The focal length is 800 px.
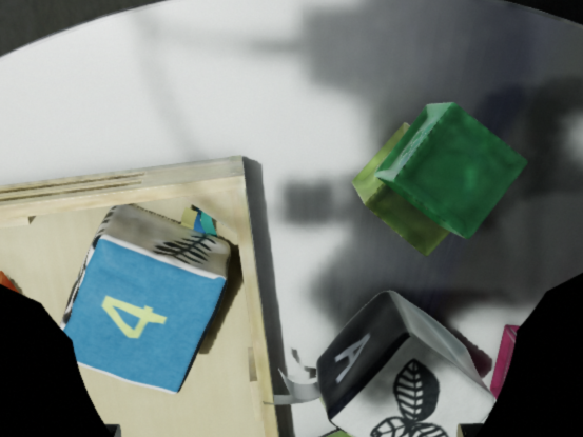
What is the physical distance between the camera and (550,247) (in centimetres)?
56.2

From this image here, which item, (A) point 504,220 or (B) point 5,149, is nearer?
(B) point 5,149

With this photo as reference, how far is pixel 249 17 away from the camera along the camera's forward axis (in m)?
0.498

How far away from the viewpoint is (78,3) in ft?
3.905

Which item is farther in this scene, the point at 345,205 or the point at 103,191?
the point at 345,205

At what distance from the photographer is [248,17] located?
498mm

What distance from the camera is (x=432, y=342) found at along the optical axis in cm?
50.6

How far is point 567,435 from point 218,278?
0.448 m

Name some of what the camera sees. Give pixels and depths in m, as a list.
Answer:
- square toy (170, 285): 0.457 m
- green block (458, 146): 0.431 m

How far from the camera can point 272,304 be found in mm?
558

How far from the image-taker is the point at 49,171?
51.7 cm

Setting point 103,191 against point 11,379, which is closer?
point 11,379

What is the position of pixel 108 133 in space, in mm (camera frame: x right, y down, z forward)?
(-118, -55, 513)

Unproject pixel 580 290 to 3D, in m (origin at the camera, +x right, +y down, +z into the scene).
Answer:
(0.006, 0.002, 0.017)

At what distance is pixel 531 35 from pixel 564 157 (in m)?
0.087

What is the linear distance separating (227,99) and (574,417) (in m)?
0.504

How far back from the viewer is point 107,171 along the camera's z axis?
52.0cm

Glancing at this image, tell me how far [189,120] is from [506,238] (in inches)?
9.19
